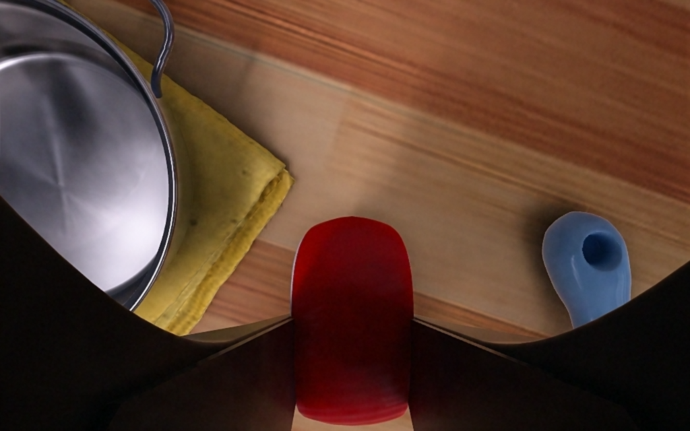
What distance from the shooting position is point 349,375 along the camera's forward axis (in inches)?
3.80

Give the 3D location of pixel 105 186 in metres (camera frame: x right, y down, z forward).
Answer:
(-0.078, -0.009, 0.130)

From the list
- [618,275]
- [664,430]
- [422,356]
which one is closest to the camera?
[664,430]

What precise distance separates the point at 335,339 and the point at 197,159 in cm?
7.5

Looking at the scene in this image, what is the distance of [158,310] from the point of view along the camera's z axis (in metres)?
0.136

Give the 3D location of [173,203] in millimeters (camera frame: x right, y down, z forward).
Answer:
(-43, -3, 102)

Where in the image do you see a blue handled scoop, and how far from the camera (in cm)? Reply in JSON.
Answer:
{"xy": [570, 253], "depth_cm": 12.6}

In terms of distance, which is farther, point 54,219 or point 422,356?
point 54,219

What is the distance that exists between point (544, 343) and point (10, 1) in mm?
137

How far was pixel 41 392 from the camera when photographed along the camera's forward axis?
2.2 cm

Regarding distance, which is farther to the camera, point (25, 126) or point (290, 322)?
point (25, 126)

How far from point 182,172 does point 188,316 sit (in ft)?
0.178

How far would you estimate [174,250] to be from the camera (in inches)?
4.81

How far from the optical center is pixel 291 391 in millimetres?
95

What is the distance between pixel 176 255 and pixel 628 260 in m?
0.146

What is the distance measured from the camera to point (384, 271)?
0.098 meters

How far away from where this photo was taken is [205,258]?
134 millimetres

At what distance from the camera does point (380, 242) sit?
0.102 meters
